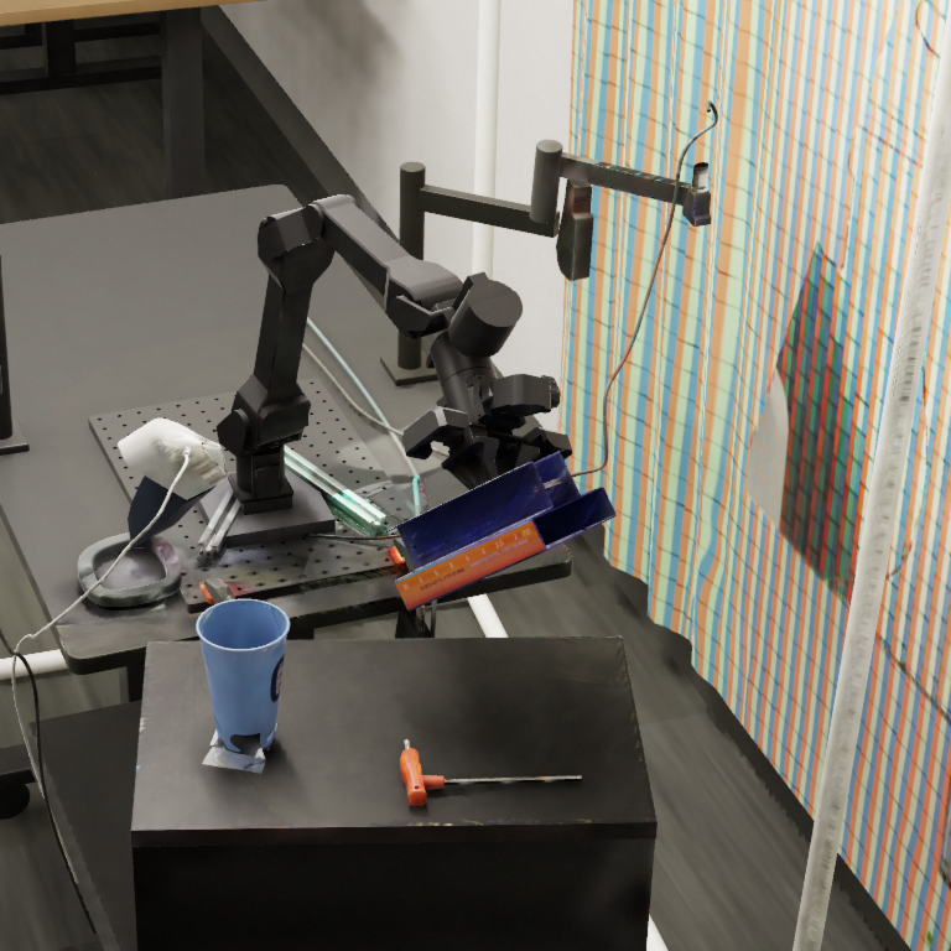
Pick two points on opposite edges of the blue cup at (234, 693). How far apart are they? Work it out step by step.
Actual span ≈ 16.5 cm
Endpoints: (226, 767), (245, 599)
Span in pixels = √((245 - 226)² + (767 - 599)²) = 169 px
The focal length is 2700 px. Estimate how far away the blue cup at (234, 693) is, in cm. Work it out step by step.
Depth = focal length · actual span / span in pixels = 2700 · 16.5 / 169 = 263.6 cm
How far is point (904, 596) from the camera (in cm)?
358.8
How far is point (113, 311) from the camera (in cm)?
365.6
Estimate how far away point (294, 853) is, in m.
2.577
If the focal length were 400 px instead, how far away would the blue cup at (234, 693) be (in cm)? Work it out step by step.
Depth = focal length · actual span / span in pixels = 400 · 16.5 / 169 = 39.1 cm
